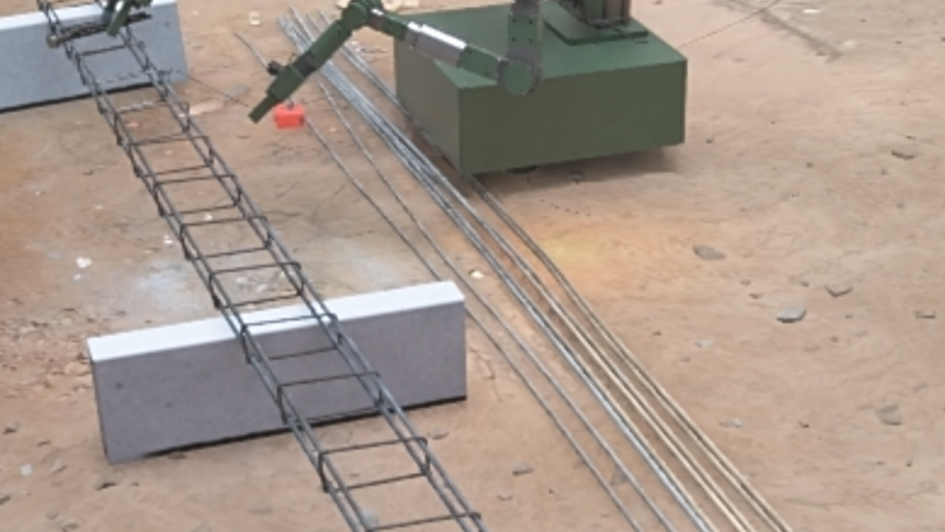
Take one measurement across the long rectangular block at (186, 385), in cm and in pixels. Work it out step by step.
Real size ~ 20.4 cm
Edges: (176, 325), (198, 448)
Size in the image = sqrt((198 - 176)**2 + (448 - 325)**2) = 125 px
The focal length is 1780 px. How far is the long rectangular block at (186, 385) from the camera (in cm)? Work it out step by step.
Distance = focal length * real size / size in the image = 1780 * 20.4 / 125 = 290.5 cm
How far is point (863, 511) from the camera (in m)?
2.703
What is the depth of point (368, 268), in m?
3.441
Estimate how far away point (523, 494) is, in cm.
274.9
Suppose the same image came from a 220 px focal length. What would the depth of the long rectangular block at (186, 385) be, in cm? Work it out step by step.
Distance = focal length * real size / size in the image = 220 * 20.4 / 125 = 35.9 cm
